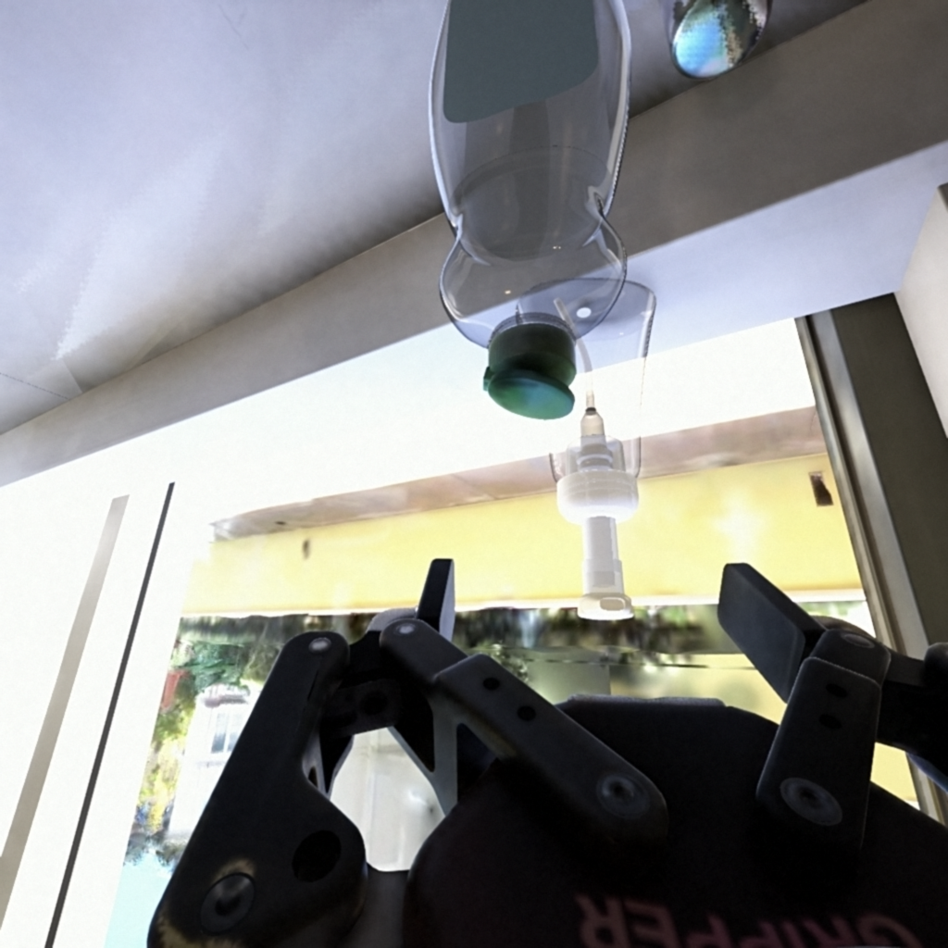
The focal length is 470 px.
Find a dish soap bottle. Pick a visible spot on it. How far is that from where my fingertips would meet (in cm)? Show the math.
Where the fingertips would meet: pixel (579, 569), depth ≈ 16.6 cm
Dish soap bottle: pixel (541, 109), depth ≈ 16.6 cm
Forward = object depth - fingertip depth = 16.6 - 16.6 = 0.0 cm
Right of the fingertips ≈ -1.3 cm
Down from the fingertips ≈ -16.1 cm
Total distance = √(forward² + right² + down²) = √(0.0² + (-1.3)² + (-16.1)²) = 16.2 cm
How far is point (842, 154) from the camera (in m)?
0.215
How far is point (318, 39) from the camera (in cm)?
25.3
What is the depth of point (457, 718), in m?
0.084
